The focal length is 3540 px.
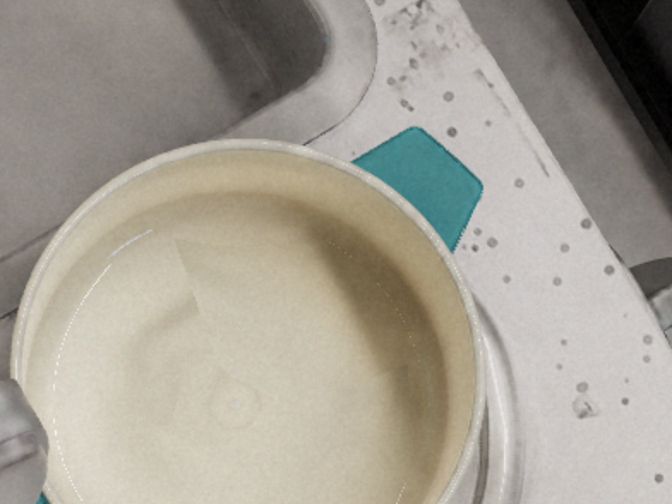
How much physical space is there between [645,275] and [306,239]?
0.436ft

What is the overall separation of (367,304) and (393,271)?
1.2cm

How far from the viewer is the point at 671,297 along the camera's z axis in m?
1.045

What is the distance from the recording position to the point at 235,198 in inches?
38.38

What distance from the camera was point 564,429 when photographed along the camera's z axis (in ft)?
3.277

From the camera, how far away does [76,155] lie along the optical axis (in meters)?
1.069

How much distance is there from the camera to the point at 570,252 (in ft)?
3.310

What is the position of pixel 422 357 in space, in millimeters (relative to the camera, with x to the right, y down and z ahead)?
(24, 29, 975)

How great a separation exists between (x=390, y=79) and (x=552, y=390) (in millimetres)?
100

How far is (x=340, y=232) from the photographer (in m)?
0.977

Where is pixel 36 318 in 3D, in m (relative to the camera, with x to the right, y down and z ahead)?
(-0.080, 0.018, 0.947)

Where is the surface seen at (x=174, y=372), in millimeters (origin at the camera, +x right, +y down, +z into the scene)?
(-44, 33, 969)

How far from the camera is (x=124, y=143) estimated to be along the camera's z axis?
1.071 meters

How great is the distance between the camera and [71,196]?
1.066 metres

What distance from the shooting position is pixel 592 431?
3.280ft
